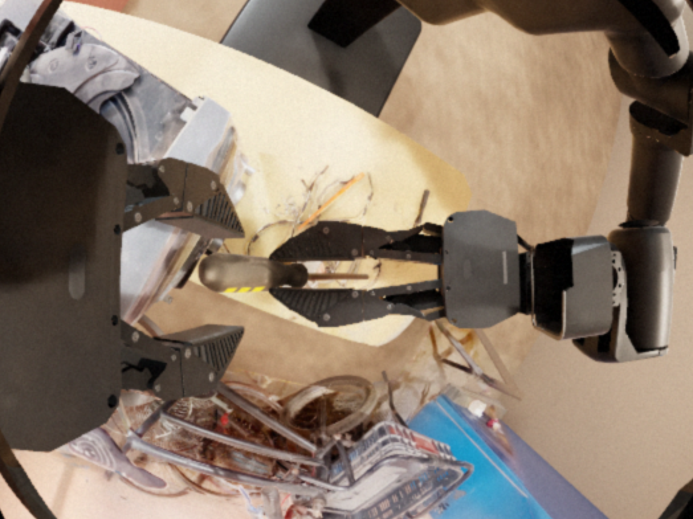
Prompt: Could you estimate how far the spot at (594,254) is from the camera?
[A] 10.7 cm [B] 6.4 cm [C] 18.0 cm
Response: A

Prompt: Estimate the distance between the camera and the spot at (157,449).
[A] 61.3 cm [B] 28.0 cm [C] 134.5 cm
Response: A

Prompt: Could you work out the distance between the spot at (594,254) and the spot at (157,449)?
[A] 94.9 cm [B] 197.2 cm
Response: A

Prompt: Compute the depth of the spot at (415,307) in camera coordinates.
[A] 12.3 cm [B] 75.9 cm [C] 22.6 cm [D] 41.4 cm
Response: C

Prompt: i need the depth for the spot at (305,223)
[A] 41.2 cm [B] 59.6 cm [C] 86.4 cm
Response: B

Prompt: How far is the spot at (504,225) from where the picture was taken?
[A] 7.5 cm [B] 4.6 cm [C] 12.0 cm [D] 19.3 cm
Response: D

Prompt: Please estimate how far the spot at (305,223) lies from the spot at (504,225).
[A] 75.5 cm [B] 127.4 cm [C] 26.6 cm [D] 44.8 cm
Response: D

Prompt: If I'm looking through this camera, how far away is the spot at (391,401)?
[A] 156.6 cm [B] 264.1 cm [C] 445.1 cm [D] 750.4 cm
Response: A

